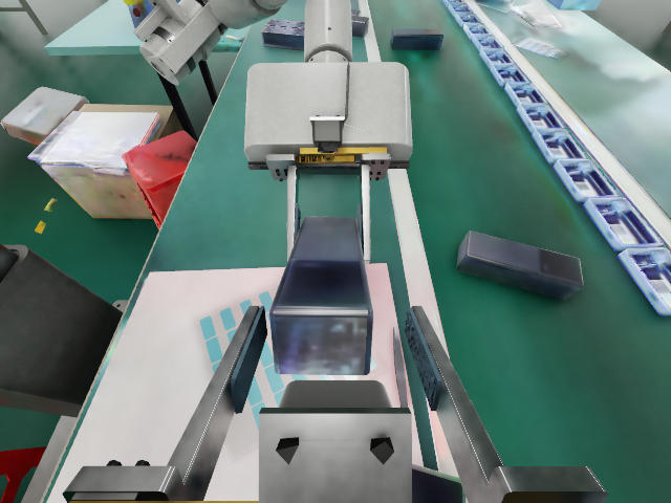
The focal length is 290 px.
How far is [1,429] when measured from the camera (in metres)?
0.977

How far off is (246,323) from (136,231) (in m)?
1.641

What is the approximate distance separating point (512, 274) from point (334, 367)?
1.262ft

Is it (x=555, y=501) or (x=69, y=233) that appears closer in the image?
(x=555, y=501)

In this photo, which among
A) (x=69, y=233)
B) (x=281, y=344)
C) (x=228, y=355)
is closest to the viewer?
(x=228, y=355)

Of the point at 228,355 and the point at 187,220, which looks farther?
the point at 187,220

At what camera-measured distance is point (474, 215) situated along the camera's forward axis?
54.5 cm

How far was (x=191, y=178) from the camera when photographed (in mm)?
585

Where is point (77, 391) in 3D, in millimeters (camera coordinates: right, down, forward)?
(-348, 189, 392)

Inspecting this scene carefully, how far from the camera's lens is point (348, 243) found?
22.6cm

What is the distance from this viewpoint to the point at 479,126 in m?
0.716

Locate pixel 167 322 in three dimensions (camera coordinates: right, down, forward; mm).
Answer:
(-236, 99, 408)

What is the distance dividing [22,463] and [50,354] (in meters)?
0.795

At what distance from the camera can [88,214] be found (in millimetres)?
1539

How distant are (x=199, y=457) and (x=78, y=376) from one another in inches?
17.30

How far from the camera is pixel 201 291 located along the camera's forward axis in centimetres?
43.6

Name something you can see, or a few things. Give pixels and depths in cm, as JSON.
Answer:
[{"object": "pale blue tray", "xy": [553, 145], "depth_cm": 66.5}]

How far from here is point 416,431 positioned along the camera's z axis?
1.095ft
